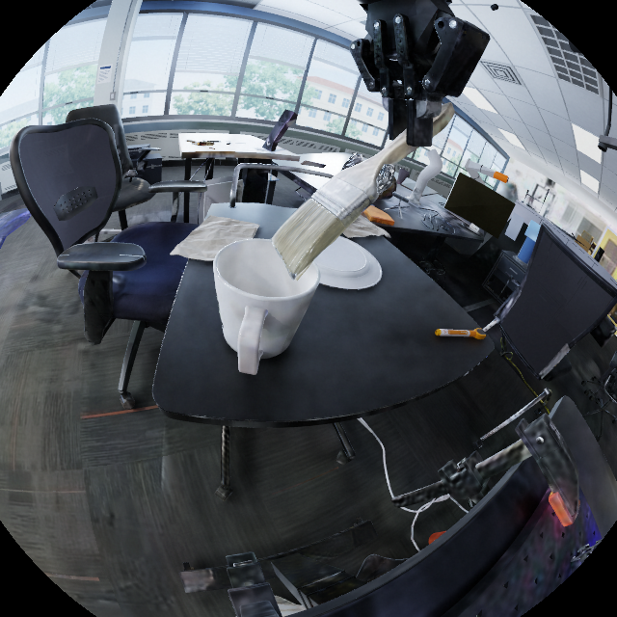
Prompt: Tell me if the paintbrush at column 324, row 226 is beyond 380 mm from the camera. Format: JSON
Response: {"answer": false}

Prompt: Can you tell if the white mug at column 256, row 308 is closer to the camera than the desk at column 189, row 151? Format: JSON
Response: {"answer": true}

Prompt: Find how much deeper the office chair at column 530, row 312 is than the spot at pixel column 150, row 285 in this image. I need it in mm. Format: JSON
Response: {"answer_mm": 197}

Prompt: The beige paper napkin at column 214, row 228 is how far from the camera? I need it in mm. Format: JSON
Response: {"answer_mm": 422}

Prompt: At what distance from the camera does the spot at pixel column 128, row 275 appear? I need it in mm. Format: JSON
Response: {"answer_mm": 621}

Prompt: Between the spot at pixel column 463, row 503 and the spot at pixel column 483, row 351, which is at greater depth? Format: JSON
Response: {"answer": "spot at pixel column 463, row 503"}

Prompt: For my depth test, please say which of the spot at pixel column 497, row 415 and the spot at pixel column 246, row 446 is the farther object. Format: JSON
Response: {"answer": "spot at pixel column 497, row 415"}

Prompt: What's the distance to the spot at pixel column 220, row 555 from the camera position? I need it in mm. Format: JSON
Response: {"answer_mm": 482}

